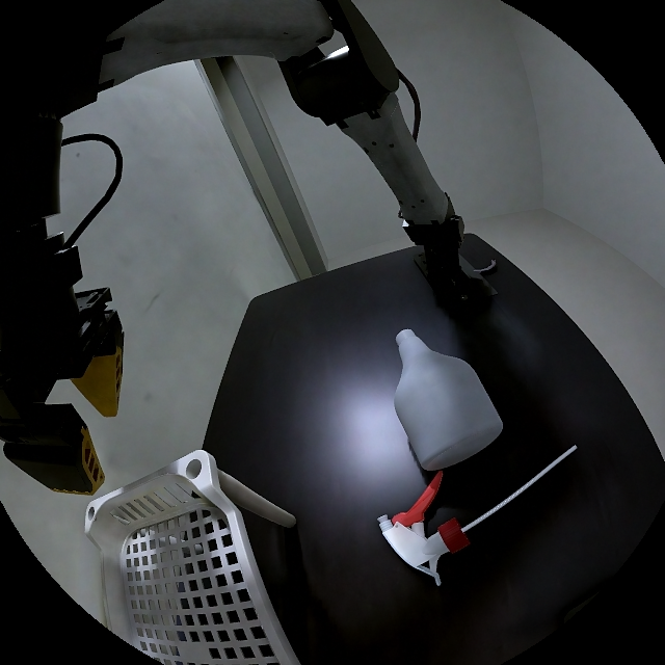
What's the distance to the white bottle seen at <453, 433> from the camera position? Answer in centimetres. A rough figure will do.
17

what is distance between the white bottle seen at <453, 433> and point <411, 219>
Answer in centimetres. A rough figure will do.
29

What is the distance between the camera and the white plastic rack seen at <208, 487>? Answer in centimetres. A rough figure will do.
12

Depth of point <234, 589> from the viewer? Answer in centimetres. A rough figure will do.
9

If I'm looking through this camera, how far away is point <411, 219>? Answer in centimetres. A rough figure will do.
34

